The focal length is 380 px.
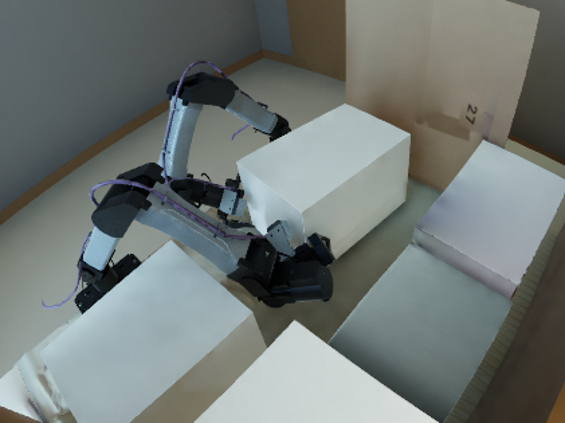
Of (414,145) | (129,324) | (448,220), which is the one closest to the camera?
(129,324)

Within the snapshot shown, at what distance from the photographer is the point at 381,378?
0.509m

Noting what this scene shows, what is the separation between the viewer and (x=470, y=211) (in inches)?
25.96

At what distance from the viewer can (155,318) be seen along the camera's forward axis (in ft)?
1.930

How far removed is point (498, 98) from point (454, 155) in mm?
207

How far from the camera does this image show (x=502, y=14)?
23.93 inches

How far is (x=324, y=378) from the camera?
0.959 ft

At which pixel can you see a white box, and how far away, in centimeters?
[348,192], 77.3 centimeters

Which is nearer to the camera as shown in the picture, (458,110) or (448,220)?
(448,220)

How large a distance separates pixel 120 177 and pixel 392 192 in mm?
624

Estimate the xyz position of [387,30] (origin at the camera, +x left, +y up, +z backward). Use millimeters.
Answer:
(-276, 476, -893)

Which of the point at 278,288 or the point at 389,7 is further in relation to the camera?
the point at 389,7

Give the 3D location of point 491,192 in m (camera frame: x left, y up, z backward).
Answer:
(-0.424, 0.037, -0.686)

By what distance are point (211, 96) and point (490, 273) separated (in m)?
0.646

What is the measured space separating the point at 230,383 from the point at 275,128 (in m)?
0.654

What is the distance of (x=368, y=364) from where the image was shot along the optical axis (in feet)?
1.728

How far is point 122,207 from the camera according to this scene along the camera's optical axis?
517mm

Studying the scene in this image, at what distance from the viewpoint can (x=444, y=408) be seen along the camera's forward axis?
0.460 metres
